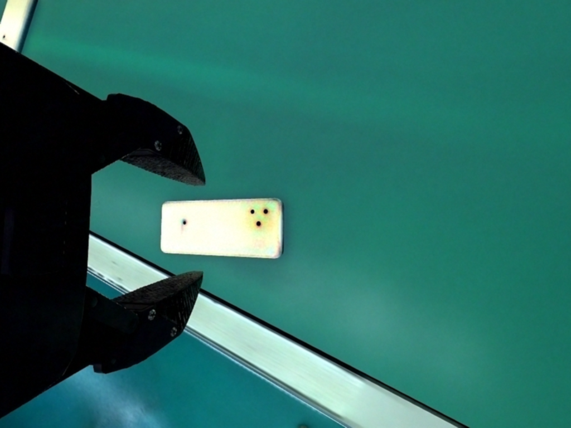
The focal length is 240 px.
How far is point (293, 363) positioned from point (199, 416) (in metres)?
0.106

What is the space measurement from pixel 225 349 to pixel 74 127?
20.2cm

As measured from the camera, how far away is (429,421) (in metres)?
0.161

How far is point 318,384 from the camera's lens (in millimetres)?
184

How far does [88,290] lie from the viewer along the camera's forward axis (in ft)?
0.275

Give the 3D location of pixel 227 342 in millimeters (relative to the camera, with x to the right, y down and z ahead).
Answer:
(-51, 113, 209)

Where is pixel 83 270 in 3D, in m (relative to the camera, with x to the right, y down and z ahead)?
(-0.057, 0.016, 0.068)

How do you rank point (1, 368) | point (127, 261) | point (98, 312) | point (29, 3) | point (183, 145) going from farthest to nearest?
point (29, 3) → point (127, 261) → point (183, 145) → point (98, 312) → point (1, 368)

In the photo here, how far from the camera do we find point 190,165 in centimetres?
15.5

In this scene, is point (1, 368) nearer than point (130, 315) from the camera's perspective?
Yes

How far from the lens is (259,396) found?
19.8 centimetres

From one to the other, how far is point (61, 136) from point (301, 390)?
8.46 inches

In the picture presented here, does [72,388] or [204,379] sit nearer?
[204,379]

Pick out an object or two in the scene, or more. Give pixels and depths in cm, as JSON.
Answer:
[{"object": "grey rail strip", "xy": [355, 404], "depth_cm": 17.5}, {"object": "cream phone back cover", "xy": [232, 224], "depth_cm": 20.6}]

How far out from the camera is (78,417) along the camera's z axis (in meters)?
0.257

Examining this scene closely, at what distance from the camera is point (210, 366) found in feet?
0.698

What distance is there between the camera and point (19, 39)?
0.318 meters
